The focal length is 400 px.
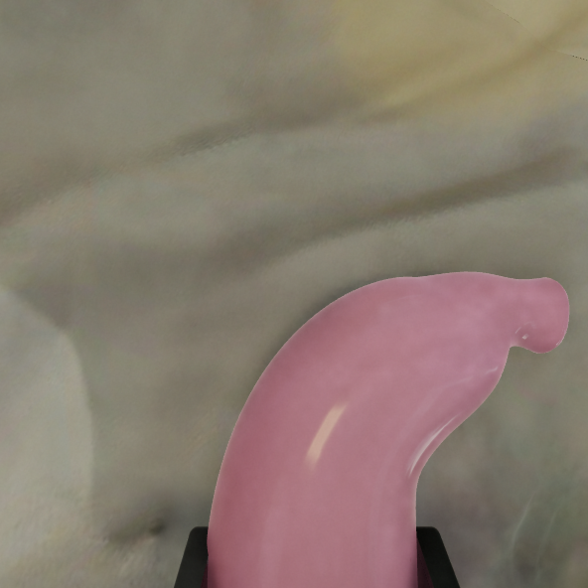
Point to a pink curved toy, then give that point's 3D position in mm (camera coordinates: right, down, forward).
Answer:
(352,435), at (13, 32, 90)

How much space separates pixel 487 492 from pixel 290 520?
92 millimetres

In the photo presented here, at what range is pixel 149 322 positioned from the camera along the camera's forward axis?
147mm

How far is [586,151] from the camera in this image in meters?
0.169

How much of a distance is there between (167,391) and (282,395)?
0.070 m

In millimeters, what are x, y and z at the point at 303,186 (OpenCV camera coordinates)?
(4, -43, 159)

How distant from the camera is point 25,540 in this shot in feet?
0.498

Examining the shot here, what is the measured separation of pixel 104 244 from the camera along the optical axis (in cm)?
14.7

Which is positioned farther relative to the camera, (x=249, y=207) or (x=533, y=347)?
(x=249, y=207)

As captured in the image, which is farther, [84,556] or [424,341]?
[84,556]

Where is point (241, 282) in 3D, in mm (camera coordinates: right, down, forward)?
(-20, -4, 153)

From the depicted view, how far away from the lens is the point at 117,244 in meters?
0.146

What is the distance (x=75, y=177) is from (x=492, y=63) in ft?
0.578

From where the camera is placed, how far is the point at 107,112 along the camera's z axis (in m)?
0.168

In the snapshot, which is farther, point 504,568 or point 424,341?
point 504,568

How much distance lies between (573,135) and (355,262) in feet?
0.354

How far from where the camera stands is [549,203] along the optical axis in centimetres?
15.6

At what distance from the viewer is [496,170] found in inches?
6.65
